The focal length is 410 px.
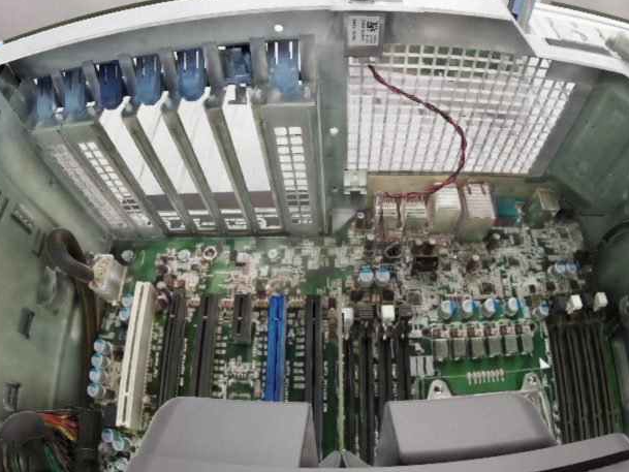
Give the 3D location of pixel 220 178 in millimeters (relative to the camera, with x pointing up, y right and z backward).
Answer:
(45, -73, -310)

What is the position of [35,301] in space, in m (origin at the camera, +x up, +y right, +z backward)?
(-0.034, -0.149, -0.182)

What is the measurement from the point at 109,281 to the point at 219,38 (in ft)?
0.521

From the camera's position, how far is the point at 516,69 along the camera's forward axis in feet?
0.942

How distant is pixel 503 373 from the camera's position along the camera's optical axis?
20.4 centimetres

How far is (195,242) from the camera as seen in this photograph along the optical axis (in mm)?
257

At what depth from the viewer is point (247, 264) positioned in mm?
247

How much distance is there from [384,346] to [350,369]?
0.023 metres

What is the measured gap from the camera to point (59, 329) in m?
0.202

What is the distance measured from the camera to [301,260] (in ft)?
0.809

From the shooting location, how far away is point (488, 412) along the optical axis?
0.043 meters

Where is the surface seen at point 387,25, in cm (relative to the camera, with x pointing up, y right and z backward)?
(8.4, 2.8, -14.6)

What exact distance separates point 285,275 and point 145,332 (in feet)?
0.296

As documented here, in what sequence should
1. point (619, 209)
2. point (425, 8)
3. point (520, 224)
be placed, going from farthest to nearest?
1. point (520, 224)
2. point (619, 209)
3. point (425, 8)

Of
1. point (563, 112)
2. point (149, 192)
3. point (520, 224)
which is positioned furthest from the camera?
point (149, 192)

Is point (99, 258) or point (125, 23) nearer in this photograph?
point (125, 23)

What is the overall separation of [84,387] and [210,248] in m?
0.120

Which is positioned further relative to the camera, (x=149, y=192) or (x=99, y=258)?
(x=149, y=192)

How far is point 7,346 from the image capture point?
0.514ft

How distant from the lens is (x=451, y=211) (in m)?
0.228

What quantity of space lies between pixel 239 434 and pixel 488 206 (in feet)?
0.709

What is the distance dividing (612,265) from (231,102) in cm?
23.9

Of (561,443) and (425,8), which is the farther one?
(561,443)
